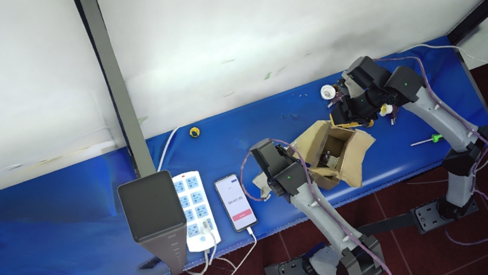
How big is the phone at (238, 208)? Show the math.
Actual size ≈ 16.5 cm
Opposite edges: (224, 177), (247, 227)
Apparent size = √((247 − 224)² + (227 − 177)²) = 55 px
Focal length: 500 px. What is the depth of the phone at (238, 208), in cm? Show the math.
Depth = focal length × actual size ÷ apparent size = 500 × 16.5 ÷ 55 = 150.0 cm
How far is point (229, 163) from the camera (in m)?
1.532
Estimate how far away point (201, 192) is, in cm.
146.4
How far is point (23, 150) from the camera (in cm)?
122.0
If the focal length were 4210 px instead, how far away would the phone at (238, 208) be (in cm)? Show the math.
Depth = focal length × actual size ÷ apparent size = 4210 × 16.5 ÷ 55 = 1263.0 cm
